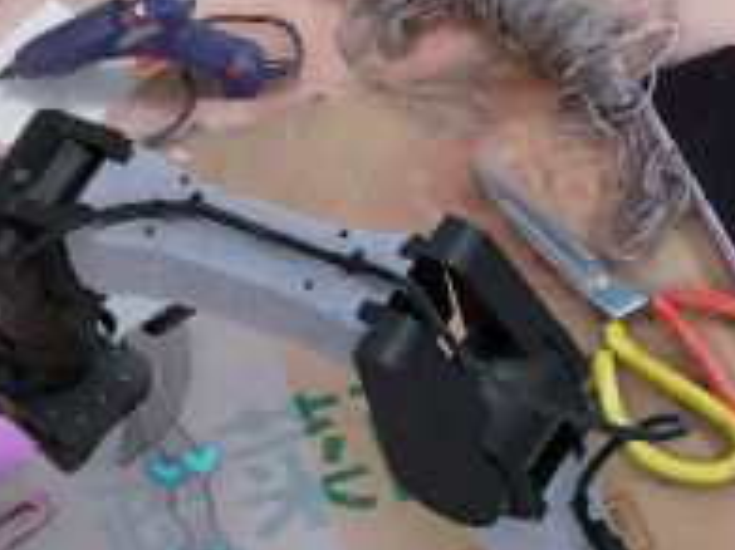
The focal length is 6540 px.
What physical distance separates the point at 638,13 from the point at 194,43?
0.873 ft

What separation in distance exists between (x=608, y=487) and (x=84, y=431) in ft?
1.14

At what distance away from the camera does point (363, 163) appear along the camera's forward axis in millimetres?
3661

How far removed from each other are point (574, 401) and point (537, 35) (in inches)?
21.00

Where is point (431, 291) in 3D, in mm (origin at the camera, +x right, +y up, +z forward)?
(31, -8, 3151)

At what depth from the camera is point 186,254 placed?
316.6 centimetres

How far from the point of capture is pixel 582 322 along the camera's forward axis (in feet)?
11.87

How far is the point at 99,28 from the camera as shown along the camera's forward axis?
3619 millimetres

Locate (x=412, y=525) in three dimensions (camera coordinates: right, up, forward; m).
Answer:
(0.025, -0.136, 3.543)

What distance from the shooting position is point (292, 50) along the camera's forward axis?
3.70 meters

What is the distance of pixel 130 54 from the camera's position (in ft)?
11.93

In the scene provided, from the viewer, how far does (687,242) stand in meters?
3.65

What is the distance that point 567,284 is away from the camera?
11.904 feet

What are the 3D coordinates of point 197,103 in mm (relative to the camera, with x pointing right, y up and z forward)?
(-95, 96, 3681)

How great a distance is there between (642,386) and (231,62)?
29.5cm

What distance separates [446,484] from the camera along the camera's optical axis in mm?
3151
